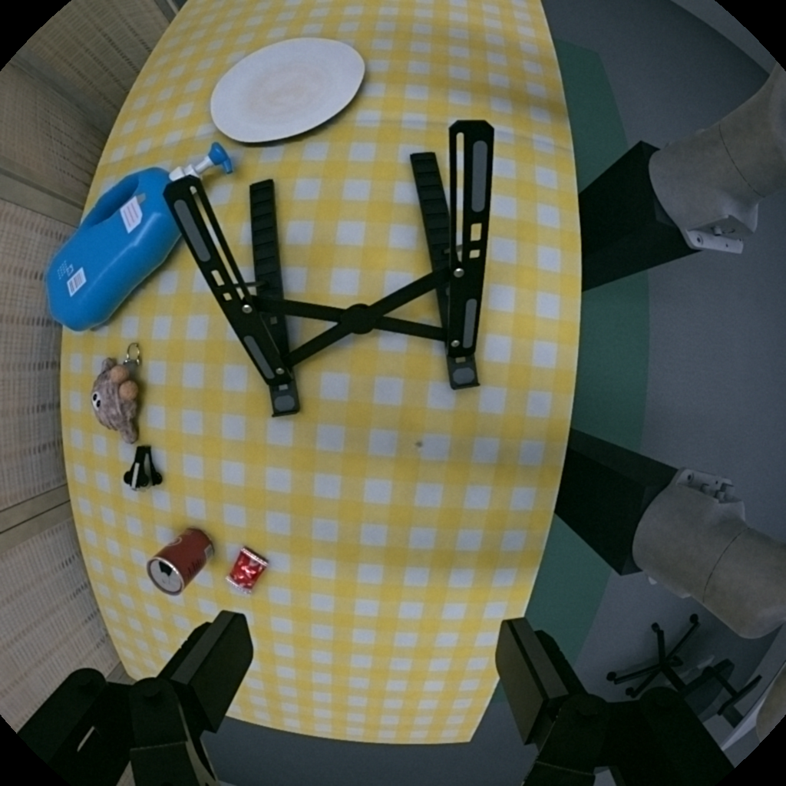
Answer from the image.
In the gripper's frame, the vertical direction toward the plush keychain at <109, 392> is up.
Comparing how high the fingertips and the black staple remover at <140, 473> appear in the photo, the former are lower.
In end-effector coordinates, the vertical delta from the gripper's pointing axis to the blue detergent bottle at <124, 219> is 0.266 metres up.
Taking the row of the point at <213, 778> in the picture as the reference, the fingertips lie above it.
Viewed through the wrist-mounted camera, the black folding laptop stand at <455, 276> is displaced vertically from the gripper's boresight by 0.164 metres up.
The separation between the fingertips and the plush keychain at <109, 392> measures 0.395 metres.
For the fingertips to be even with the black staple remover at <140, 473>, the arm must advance 0.240 metres.
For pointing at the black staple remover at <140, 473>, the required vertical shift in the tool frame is down.
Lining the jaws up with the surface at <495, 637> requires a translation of 0.147 metres right and 0.265 metres down.
